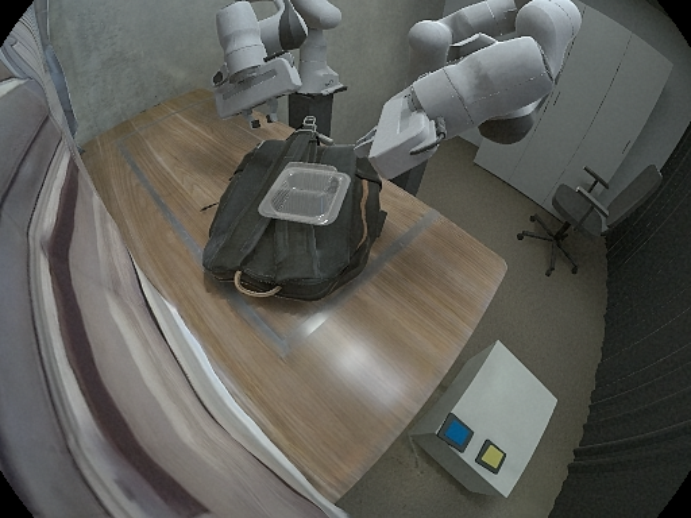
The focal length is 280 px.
Operator: How far apart are point <178, 12> and the white box at <473, 418> in real space, point to point?
Robot: 206.7 cm.
Operator: in the picture how much farther away the white box at <473, 418> is than point <114, 209>
Robot: 30.8 cm.
Operator: Estimate the camera's range to point <533, 282>.
Robot: 165.3 cm.
Operator: How much distance lies between point <381, 140> and the clear clamshell container at <302, 194>, point to point?
Robot: 17.1 cm.
